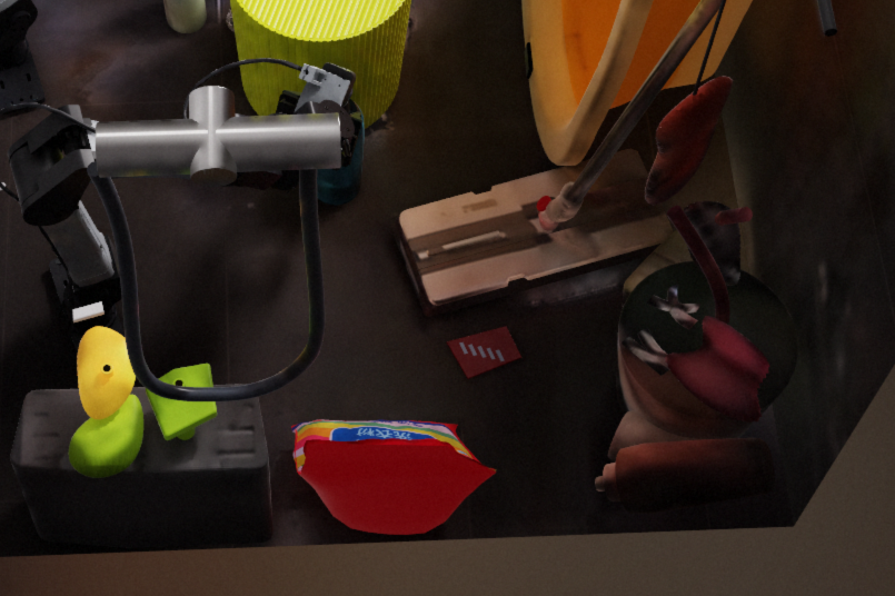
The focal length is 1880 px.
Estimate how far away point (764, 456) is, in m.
2.318
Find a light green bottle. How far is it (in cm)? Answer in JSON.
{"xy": [191, 15], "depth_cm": 277.3}
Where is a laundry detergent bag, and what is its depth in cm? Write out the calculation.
Pixel: (385, 468)
Edge pixels: (302, 477), (488, 477)
Span in pixels = 488 - 302 = 186 px
True span ~ 22.5 cm
Depth = focal length * true span / span in pixels = 1880 * 22.5 / 186 = 227.4 cm
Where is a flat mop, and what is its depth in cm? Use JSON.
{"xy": [530, 215], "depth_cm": 259.6}
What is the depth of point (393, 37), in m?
2.548
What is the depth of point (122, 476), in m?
2.208
